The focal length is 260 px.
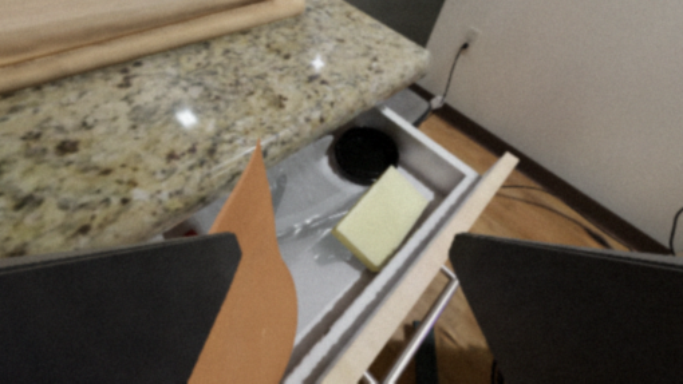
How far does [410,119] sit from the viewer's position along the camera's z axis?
0.589 meters

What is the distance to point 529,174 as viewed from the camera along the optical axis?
1.468m

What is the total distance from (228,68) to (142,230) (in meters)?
0.177

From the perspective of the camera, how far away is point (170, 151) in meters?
0.197

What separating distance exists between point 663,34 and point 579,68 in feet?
0.749

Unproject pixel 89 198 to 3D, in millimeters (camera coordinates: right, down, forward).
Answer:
(-164, 4, 168)

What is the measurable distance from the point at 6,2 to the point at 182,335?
0.342m

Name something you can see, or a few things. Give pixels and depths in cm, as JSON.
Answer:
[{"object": "yellow sponge", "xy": [383, 205], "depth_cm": 30.3}, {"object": "black bowl", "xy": [354, 161], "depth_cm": 38.1}, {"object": "wooden cutting board", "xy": [226, 22], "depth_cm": 28.4}]

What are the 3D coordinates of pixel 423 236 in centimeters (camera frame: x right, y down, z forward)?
(8.8, 4.7, 27.5)

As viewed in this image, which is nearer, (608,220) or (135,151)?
(135,151)

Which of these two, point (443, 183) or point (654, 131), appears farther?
point (654, 131)

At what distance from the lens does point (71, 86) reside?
21.8 centimetres

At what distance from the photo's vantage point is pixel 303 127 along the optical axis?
0.788 feet

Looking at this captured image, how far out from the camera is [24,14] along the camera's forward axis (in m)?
0.207

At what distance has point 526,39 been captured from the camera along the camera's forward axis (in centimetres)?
115.7

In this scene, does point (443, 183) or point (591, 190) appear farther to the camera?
point (591, 190)

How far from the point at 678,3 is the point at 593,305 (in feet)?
4.867

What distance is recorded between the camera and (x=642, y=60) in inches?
37.84
